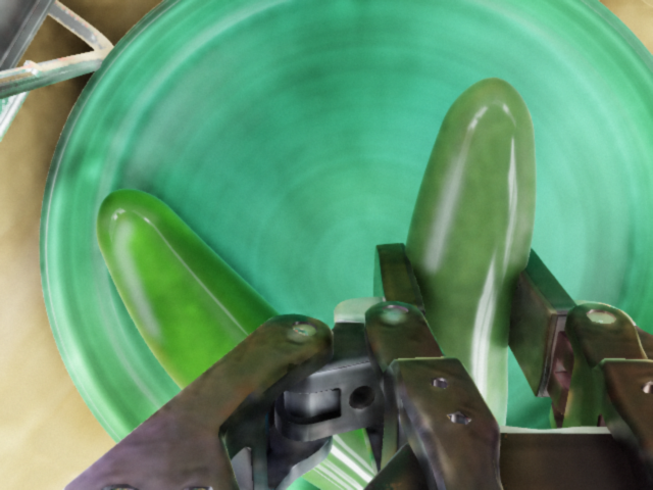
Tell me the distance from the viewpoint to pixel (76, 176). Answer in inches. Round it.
7 in

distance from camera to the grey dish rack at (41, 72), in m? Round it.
0.13 m

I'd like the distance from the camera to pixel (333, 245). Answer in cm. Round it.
20 cm

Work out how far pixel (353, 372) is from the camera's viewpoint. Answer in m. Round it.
0.12 m

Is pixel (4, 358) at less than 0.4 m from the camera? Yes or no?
yes

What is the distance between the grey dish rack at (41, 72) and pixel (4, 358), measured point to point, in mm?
125 mm

